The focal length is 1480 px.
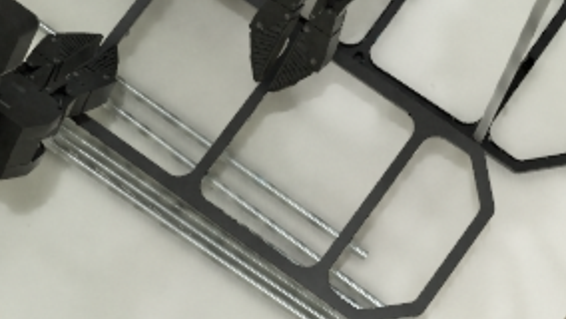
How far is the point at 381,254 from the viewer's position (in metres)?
1.336

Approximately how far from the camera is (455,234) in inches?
52.76

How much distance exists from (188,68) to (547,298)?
1.262ft

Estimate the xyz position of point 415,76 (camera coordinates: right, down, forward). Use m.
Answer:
(0.121, -0.076, 1.376)

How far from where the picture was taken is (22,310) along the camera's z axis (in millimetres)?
1325

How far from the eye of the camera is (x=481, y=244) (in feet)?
4.389

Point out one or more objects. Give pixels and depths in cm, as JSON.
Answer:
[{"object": "silver metal rod", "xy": [303, 308], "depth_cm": 131.6}]

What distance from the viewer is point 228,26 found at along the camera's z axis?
1389 millimetres

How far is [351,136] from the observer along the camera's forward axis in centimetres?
136.3

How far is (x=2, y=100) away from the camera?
3.633ft

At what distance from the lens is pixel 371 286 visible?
1329 millimetres

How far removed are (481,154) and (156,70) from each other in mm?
321

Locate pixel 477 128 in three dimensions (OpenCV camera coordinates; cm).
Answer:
(17.1, -2.7, 132.4)

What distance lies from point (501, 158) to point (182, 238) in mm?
296
